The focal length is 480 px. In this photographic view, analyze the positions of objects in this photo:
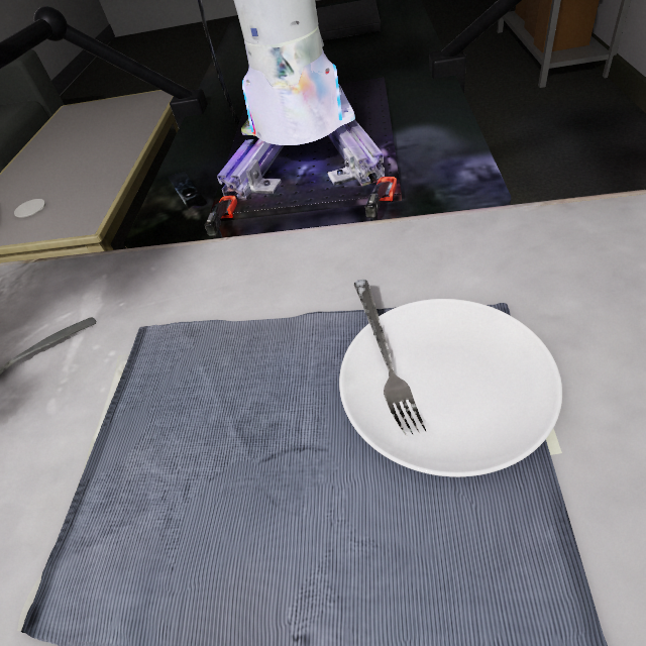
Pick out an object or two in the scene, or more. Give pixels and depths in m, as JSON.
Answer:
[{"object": "fork", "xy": [395, 388], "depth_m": 0.454}, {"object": "white plate", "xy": [498, 412], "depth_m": 0.425}]

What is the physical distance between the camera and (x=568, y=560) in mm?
346

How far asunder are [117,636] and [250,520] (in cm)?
12.3

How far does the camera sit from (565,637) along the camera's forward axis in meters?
0.316

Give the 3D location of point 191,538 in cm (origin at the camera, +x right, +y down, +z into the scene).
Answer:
(-11.0, 18.0, 40.0)

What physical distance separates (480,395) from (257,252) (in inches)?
14.15

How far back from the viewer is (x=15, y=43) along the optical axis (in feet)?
2.634

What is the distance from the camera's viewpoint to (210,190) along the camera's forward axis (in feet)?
2.772

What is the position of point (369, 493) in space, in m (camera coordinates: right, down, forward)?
(0.039, 0.143, 0.403)

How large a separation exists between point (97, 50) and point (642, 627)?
45.91 inches

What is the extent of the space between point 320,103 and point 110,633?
69.3 centimetres

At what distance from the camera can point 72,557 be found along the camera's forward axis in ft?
1.323

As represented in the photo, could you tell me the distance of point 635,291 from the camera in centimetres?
51.0

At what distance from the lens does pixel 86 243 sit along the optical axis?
1.362 metres

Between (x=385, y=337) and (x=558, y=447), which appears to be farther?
(x=385, y=337)

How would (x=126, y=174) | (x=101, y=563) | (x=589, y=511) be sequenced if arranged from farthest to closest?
(x=126, y=174), (x=101, y=563), (x=589, y=511)

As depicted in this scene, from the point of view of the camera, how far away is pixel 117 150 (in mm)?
1716

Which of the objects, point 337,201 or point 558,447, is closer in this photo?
point 558,447
